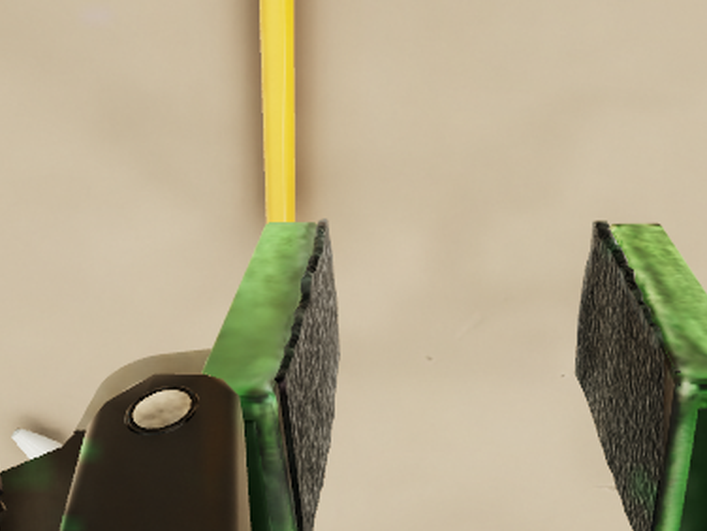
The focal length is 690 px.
Q: What's the camera depth reading for the spot at pixel (266,128) (mm)? Format: JSON
A: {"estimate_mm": 166}
Q: depth from camera for the spot at pixel (320,447)
I need it in mm. Format: JSON
A: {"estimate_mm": 83}
Q: For the spot at pixel (375,270) and the spot at pixel (40,42), which is farther from the camera? Format: JSON
A: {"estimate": "spot at pixel (375,270)"}
